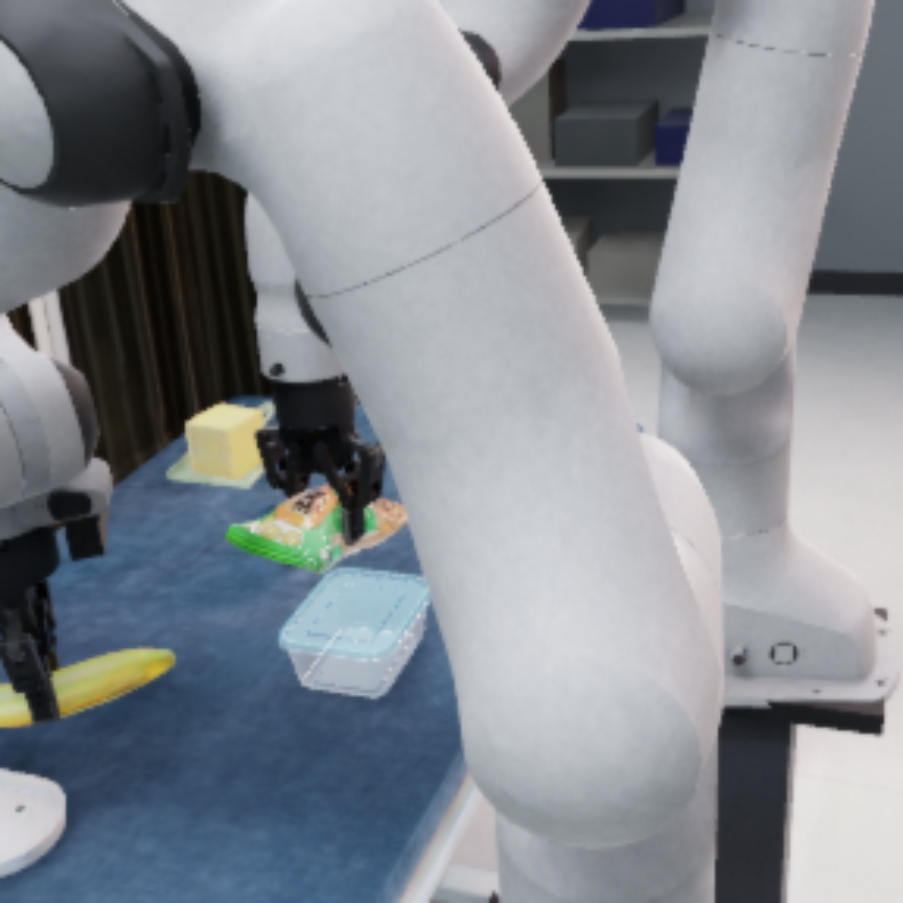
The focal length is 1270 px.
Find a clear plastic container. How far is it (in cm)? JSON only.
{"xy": [349, 678], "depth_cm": 112.8}
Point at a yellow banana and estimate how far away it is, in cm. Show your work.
Position in the image: (73, 697)
Endpoints: (56, 695), (175, 655)
Span in pixels = √((175 − 56)² + (695 − 655)²) = 126 px
Actual span ≈ 10.5 cm
Depth = focal length × actual span / span in pixels = 1270 × 10.5 / 126 = 105.8 cm
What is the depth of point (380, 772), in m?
1.041
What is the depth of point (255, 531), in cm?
116.3
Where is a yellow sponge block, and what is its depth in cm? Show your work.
Position in the image: (230, 437)
Endpoints: (224, 405), (224, 475)
Span in pixels = 475 − 405 = 70 px
Actual span ≈ 9.3 cm
Depth = focal length × actual span / span in pixels = 1270 × 9.3 / 70 = 168.7 cm
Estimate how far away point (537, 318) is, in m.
0.500
